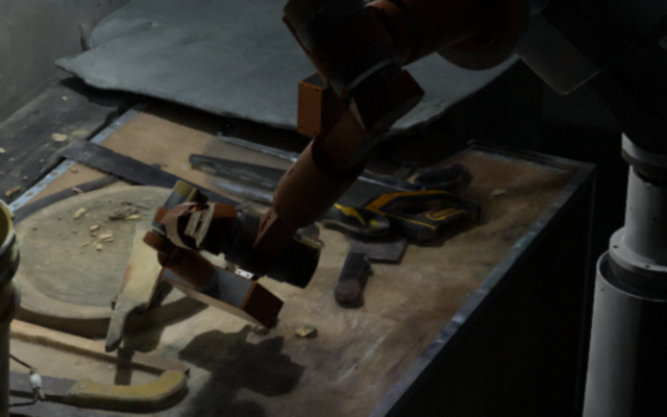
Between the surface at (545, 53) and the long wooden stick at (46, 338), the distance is 0.96 m.
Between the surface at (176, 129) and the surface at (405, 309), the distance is 0.70 m.
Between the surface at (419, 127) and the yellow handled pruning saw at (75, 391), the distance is 0.90 m.
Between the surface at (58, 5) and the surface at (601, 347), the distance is 1.53 m.
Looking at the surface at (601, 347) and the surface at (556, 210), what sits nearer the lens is the surface at (601, 347).
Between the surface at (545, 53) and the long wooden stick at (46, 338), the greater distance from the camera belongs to the long wooden stick at (46, 338).
